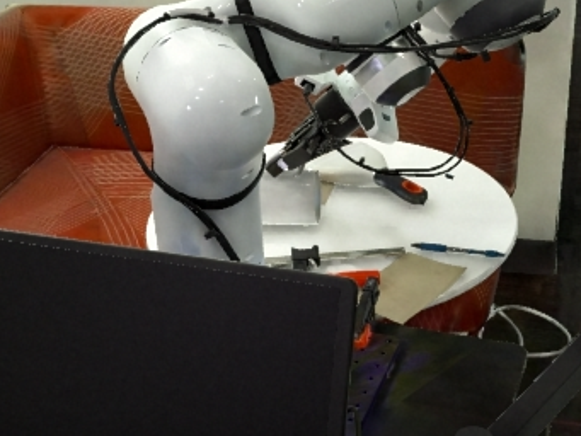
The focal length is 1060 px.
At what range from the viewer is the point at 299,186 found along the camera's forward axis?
5.516 ft

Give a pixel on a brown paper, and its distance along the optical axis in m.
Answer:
(413,290), 1.543 m

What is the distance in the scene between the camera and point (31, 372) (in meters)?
0.77

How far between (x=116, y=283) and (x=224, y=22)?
0.34m

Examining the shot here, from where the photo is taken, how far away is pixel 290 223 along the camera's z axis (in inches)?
67.52

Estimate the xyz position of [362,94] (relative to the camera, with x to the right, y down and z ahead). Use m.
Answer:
(0.105, -0.182, 1.579)

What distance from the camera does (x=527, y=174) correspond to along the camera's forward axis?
2831 millimetres

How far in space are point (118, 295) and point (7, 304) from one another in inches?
3.65

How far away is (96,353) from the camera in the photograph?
747 millimetres

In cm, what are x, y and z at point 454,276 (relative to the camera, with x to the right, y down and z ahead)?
(24.0, 8.7, 156.2)

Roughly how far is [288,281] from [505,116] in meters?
1.82

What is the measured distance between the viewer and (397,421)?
44.97 inches

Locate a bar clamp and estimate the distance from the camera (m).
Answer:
(314, 261), 1.606 m

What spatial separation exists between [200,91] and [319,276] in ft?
0.90

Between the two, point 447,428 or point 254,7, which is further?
point 447,428

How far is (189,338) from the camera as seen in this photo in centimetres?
72.2

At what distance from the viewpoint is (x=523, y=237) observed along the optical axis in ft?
9.57
